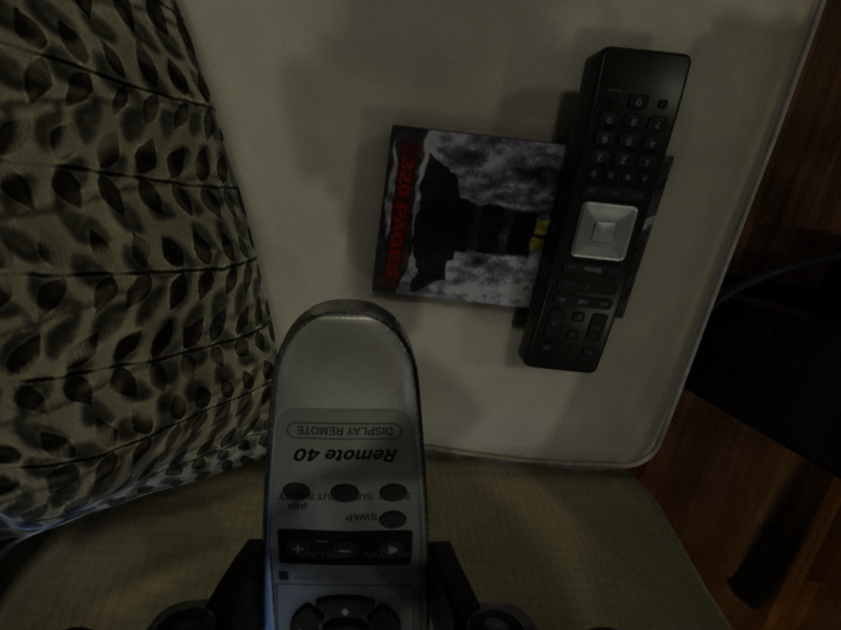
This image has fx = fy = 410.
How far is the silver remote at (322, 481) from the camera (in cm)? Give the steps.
True size ≈ 4.0 cm
Endpoints: (264, 481), (425, 481)
Size in pixels = 425 - 264 = 161 px
Distance = focal length · true size / size in pixels = 410 · 4.0 / 161 = 10.2 cm
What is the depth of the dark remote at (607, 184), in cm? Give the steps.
True size ≈ 18.6 cm
Endpoints: (561, 370), (641, 49)
Size in pixels = √((641 - 561)² + (370 - 49)²) = 331 px
Distance = focal length · true size / size in pixels = 410 · 18.6 / 331 = 23.0 cm
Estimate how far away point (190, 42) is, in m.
0.247
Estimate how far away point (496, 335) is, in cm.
31.2
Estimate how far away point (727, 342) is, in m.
0.356
